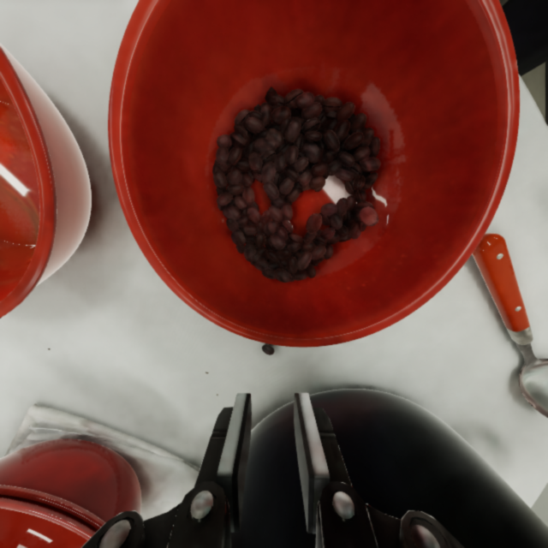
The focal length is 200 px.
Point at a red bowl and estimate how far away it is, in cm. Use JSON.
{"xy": [455, 107], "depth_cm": 8.6}
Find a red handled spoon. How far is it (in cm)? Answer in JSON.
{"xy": [534, 387], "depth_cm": 17.2}
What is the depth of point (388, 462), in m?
0.11
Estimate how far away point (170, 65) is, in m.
0.08
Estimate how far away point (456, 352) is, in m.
0.17
